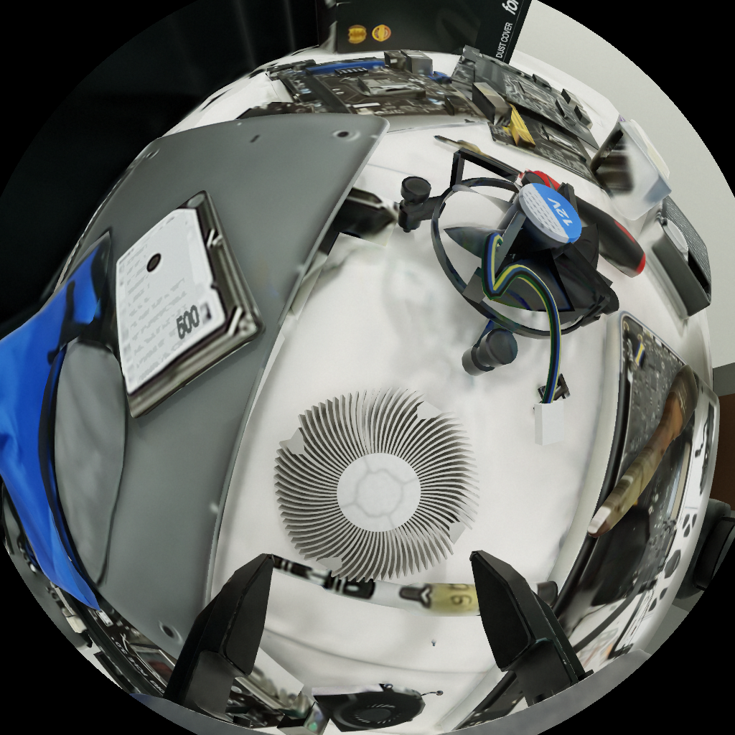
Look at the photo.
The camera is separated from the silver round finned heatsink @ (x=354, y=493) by 0.101 m.
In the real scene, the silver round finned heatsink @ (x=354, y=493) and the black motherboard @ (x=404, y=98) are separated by 0.323 m, point to point.
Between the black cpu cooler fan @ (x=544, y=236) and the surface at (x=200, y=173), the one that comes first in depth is the black cpu cooler fan @ (x=544, y=236).
